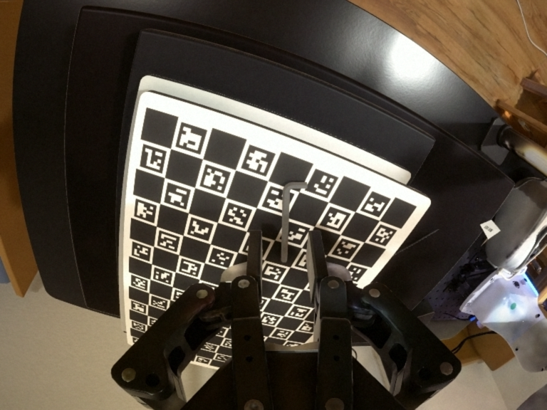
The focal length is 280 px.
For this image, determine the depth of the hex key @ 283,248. It's about 183 mm away.
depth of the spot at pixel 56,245 I'd say 343 mm.
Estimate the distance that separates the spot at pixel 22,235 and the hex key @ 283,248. Estimated: 999 mm.
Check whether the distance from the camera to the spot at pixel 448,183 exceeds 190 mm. yes
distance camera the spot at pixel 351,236 Roughly 183 mm from the viewpoint.
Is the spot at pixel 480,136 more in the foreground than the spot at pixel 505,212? yes
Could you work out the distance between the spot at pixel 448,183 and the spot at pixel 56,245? I'd say 542 mm.
